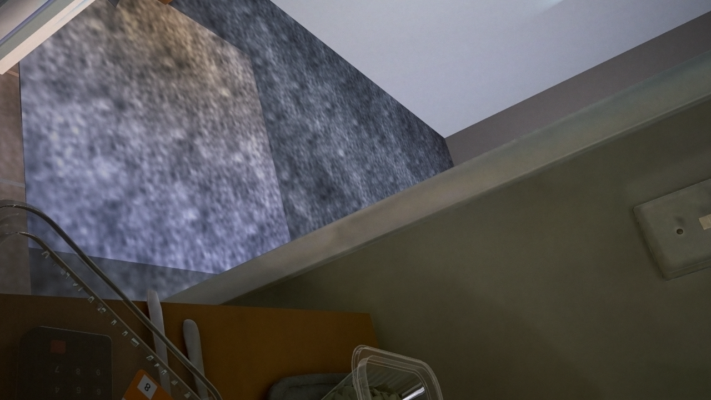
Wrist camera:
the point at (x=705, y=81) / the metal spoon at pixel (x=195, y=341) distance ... 487 mm
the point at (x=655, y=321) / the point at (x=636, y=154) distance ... 157 mm
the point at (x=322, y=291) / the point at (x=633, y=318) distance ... 339 mm
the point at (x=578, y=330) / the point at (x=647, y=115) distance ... 212 mm
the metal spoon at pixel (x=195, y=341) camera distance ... 393 mm
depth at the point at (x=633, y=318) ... 542 mm
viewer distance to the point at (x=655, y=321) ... 533 mm
